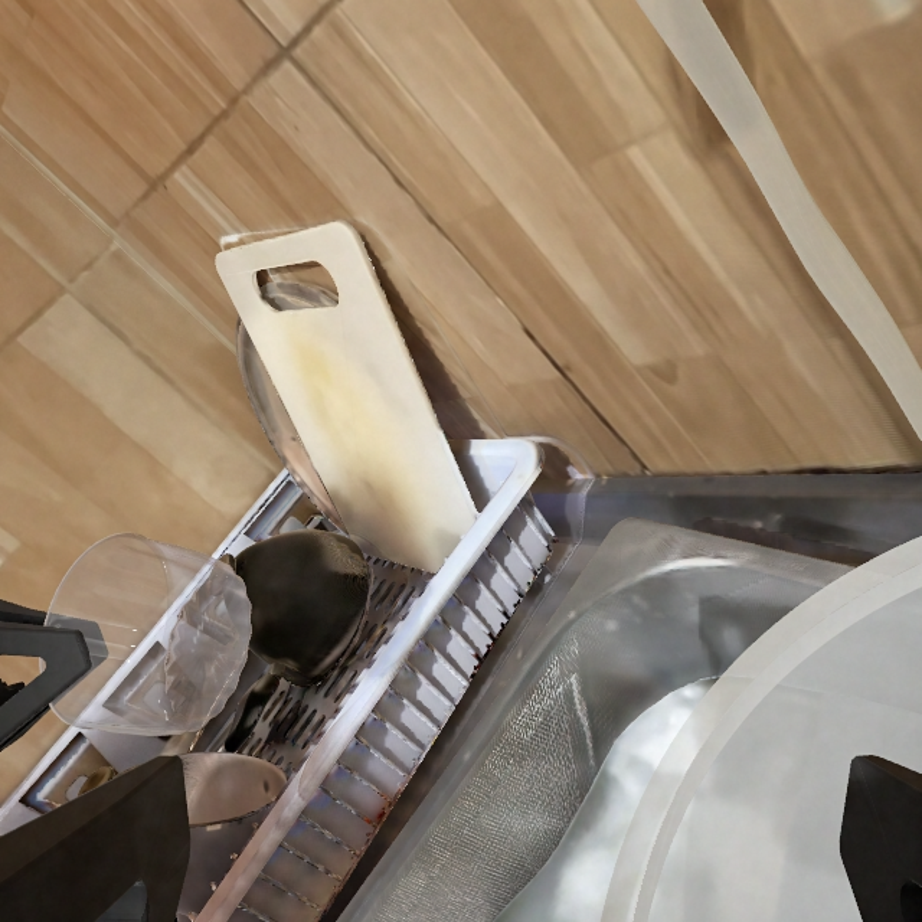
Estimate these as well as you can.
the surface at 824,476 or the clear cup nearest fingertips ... The clear cup.
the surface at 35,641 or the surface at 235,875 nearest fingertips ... The surface at 35,641.
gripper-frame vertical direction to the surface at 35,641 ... Down.
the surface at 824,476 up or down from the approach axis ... Down.
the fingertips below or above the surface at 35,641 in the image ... Below.
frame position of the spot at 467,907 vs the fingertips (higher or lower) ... Lower.
